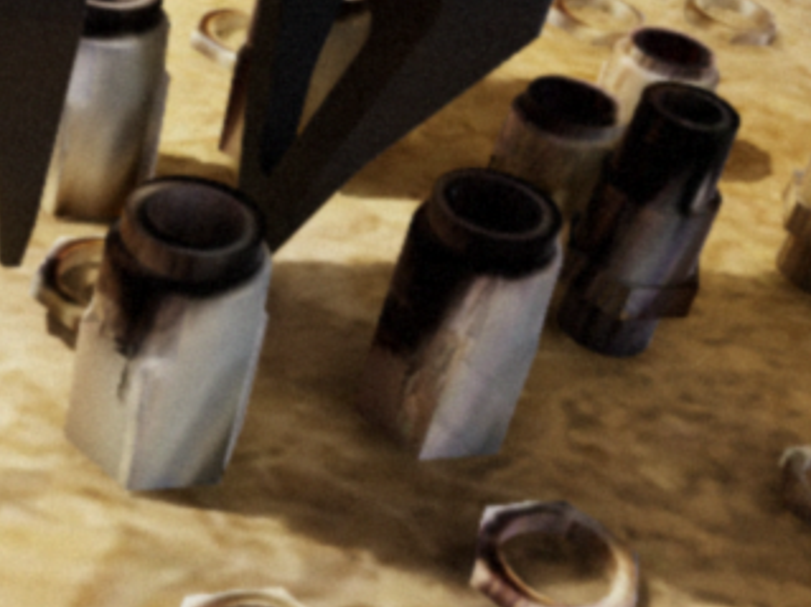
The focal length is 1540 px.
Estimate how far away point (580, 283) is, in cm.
28.5
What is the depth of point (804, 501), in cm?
26.5
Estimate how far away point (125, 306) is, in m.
0.223
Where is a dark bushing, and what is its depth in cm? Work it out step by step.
Position in the image: (616, 285)
Endpoints: (606, 355), (678, 81)
Size in pixels = √((678 - 606)² + (355 - 81)²) = 283 px
Actual size ≈ 5.3 cm
Depth = focal length × actual size / size in pixels = 1540 × 5.3 / 283 = 28.8 cm
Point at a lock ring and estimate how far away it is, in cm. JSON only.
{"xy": [57, 300], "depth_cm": 26.8}
